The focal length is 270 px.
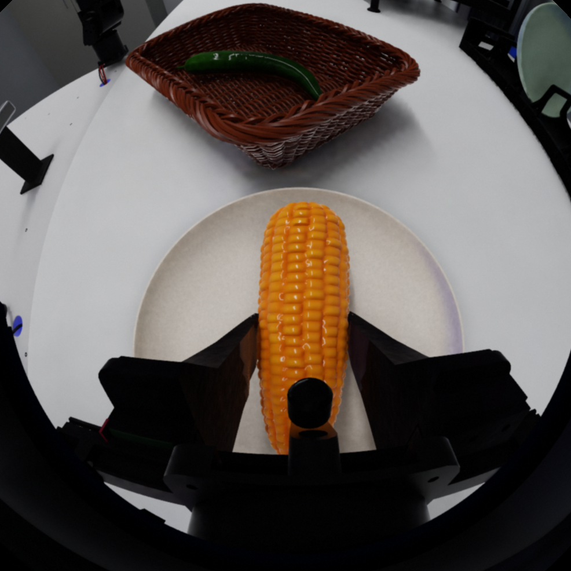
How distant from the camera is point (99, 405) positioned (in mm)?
159

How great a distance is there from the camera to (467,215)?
0.622 ft

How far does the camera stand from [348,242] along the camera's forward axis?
0.590ft

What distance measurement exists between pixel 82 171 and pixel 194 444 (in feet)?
1.076

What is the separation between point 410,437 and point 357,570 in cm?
7.4

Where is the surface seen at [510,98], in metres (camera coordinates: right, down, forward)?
(0.352, -0.288, 0.240)

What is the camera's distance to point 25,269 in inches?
8.62

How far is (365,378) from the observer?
10.6cm

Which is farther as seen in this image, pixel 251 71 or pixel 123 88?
pixel 123 88

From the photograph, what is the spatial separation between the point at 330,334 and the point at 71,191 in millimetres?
306

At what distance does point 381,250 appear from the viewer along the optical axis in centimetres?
17.4

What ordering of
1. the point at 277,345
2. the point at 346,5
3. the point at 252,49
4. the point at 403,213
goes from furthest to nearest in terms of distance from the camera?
1. the point at 346,5
2. the point at 252,49
3. the point at 403,213
4. the point at 277,345

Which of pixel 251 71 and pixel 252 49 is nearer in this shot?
pixel 251 71

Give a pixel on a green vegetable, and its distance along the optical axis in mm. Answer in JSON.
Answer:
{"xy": [266, 63], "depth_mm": 206}

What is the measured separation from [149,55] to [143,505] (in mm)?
459

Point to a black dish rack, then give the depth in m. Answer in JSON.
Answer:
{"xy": [509, 80], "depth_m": 0.261}

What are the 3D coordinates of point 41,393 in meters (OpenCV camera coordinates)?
(-0.224, 0.101, 0.161)

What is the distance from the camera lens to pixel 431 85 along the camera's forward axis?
24.5 cm

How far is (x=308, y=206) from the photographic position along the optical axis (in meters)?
0.128
